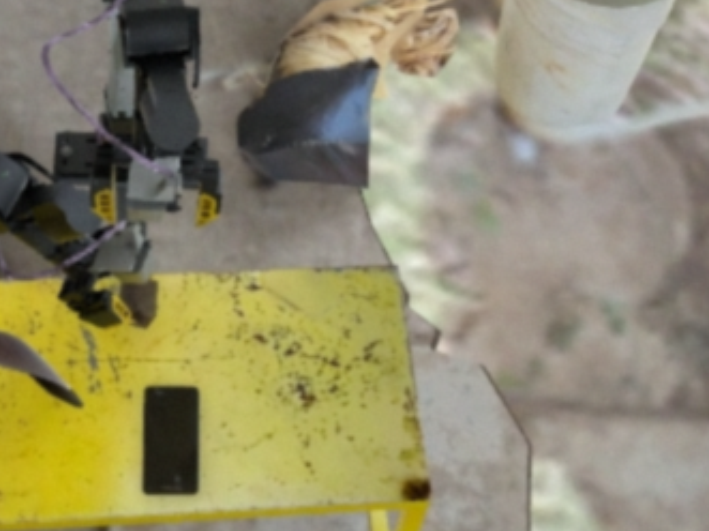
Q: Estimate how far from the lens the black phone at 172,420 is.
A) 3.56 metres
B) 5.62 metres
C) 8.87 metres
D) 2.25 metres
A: D
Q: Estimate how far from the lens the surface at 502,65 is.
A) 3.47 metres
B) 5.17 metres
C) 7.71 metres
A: A
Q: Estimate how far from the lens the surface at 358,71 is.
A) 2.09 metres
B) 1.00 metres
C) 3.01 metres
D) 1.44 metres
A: C
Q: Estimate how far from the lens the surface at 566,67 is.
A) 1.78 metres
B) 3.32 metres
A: B
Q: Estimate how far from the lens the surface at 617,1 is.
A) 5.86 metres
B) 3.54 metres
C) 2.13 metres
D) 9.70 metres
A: B
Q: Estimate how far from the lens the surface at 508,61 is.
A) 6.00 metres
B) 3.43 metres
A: B
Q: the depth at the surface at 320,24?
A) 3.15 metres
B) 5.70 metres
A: A
